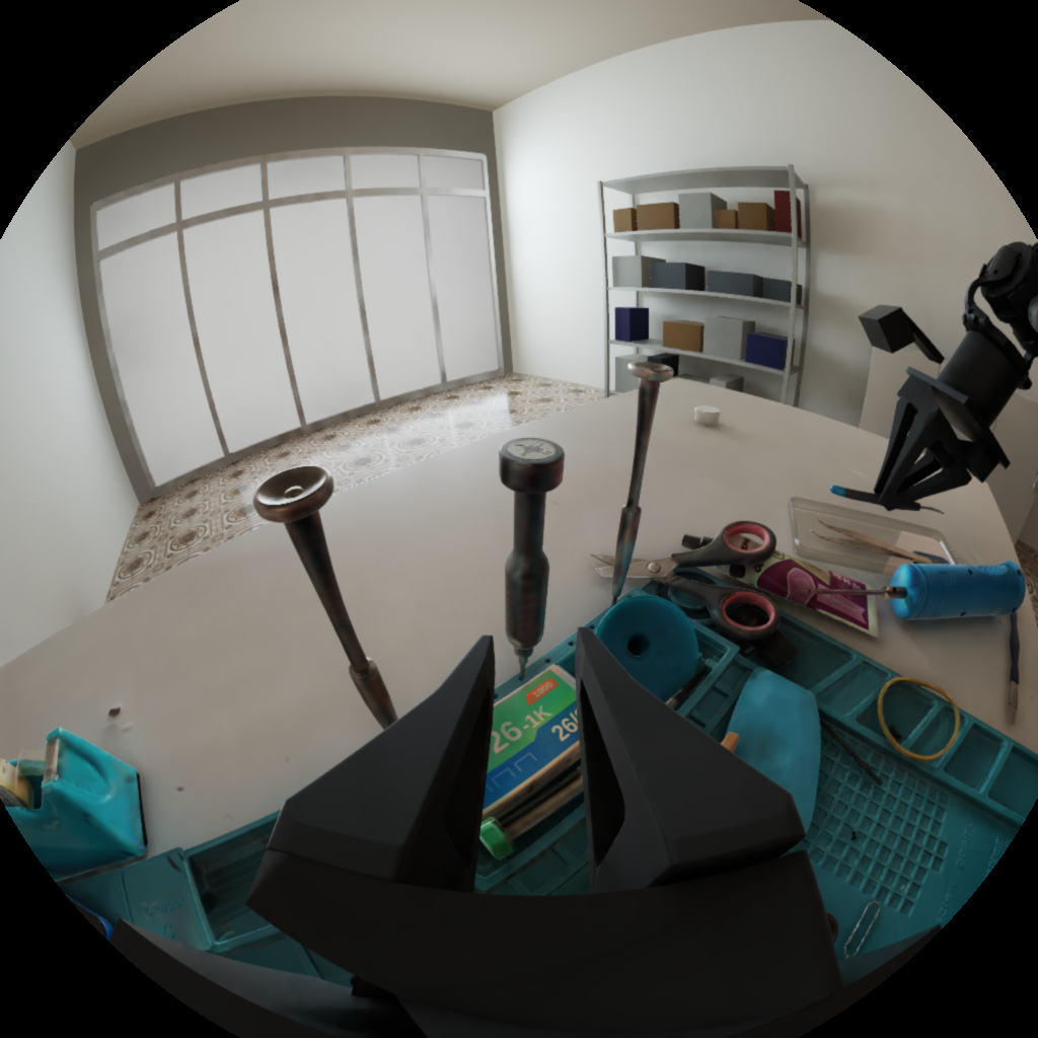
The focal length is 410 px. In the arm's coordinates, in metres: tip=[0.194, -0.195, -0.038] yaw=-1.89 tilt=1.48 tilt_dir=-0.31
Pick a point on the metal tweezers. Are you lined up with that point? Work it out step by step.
Metal tweezers: pixel (873, 542)
Going straight down, the gripper lands at: (540, 732)
Gap right in the image ≈ 0.254 m
Gap up in the image ≈ 0.112 m
Image right, in the arm's axes = (cos(yaw), sin(yaw)) = (cos(-1.89), sin(-1.89)) = (-0.314, -0.949)
Image up, in the arm's axes = (-sin(yaw), cos(yaw)) = (0.949, -0.314)
Move = gap right × image right + gap up × image up = 0.254 × (-0.314, -0.949) + 0.112 × (0.949, -0.314) = (0.027, -0.276) m
Target = tip + move = (0.194, -0.195) + (0.027, -0.276) = (0.221, -0.471) m
Length of the move = √(0.027² + (-0.276)²) = 0.277 m
Lined up (within 0.02 m)? 0.277 ≥ 0.02, so no
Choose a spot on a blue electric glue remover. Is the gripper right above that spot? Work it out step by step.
Blue electric glue remover: pixel (919, 582)
Going straight down, the gripper lands at: (540, 732)
Gap right in the image ≈ 0.228 m
Gap up in the image ≈ 0.043 m
Image right, in the arm's axes = (cos(yaw), sin(yaw)) = (cos(-1.89), sin(-1.89)) = (-0.314, -0.949)
Image up, in the arm's axes = (-sin(yaw), cos(yaw)) = (0.949, -0.314)
Move = gap right × image right + gap up × image up = 0.228 × (-0.314, -0.949) + 0.043 × (0.949, -0.314) = (-0.031, -0.230) m
Target = tip + move = (0.194, -0.195) + (-0.031, -0.230) = (0.163, -0.425) m
Length of the move = √((-0.031)² + (-0.230)²) = 0.232 m
Lined up (within 0.02 m)? 0.232 ≥ 0.02, so no
